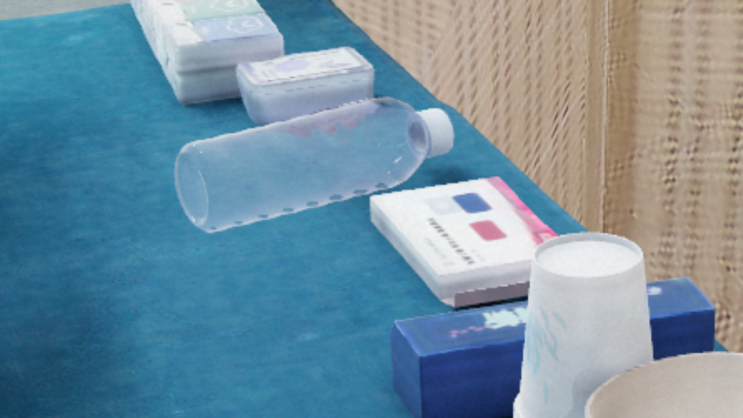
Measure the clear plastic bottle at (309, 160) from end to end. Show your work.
Physical size: about 16.4 cm
Opposite edges: (178, 193), (429, 130)
Size in the image = sqrt((429 - 178)^2 + (193 - 130)^2) = 259 px
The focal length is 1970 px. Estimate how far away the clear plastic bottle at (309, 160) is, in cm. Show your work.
Distance = focal length * physical size / size in the image = 1970 * 16.4 / 259 = 124.7 cm
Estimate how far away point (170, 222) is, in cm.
123.2
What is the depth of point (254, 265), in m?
1.17
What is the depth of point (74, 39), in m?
1.57
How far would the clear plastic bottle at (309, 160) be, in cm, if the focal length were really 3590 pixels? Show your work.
Distance = focal length * physical size / size in the image = 3590 * 16.4 / 259 = 227.3 cm
